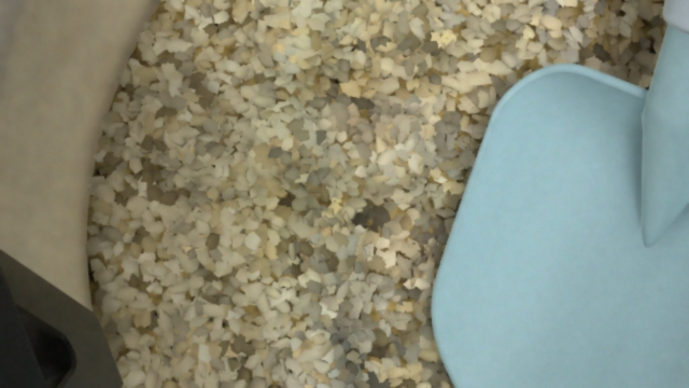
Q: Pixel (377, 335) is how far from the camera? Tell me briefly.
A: Close to 0.266 m.
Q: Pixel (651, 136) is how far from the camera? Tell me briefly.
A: Close to 0.230 m.
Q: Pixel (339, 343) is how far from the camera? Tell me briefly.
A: Close to 0.254 m.
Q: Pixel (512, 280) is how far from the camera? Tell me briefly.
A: Close to 0.262 m.
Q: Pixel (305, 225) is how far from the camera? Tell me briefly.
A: Close to 0.252 m.
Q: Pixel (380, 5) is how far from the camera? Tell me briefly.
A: Close to 0.259 m.
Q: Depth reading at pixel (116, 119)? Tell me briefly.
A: I'd estimate 0.257 m.
